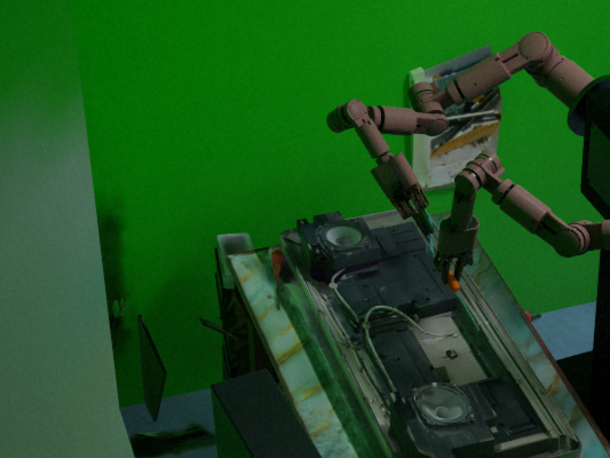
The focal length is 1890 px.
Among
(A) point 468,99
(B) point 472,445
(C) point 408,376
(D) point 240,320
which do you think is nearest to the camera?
(B) point 472,445

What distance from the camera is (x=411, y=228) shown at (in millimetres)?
4674

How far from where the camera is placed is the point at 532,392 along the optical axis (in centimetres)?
417.1

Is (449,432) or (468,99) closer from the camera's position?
(449,432)

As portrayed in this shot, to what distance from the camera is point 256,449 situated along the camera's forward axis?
12.003 feet

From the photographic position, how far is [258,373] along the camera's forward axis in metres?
3.840

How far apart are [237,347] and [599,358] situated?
39.46 inches

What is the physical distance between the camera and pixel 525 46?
460.4 centimetres

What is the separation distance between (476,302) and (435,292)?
10.3 centimetres

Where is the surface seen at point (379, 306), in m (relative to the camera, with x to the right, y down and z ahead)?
(0.174, 0.180, 4.406)

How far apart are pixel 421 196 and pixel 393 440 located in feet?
2.193

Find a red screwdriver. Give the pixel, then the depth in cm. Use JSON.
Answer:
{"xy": [275, 263], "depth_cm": 461.7}

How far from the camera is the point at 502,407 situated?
13.640ft

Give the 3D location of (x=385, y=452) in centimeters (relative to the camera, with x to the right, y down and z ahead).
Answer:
(17.3, 48.4, 408.1)

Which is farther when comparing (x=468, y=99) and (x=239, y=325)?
(x=239, y=325)

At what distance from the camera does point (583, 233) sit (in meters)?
4.076

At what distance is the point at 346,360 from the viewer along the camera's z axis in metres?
4.315

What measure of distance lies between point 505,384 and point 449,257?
12.39 inches
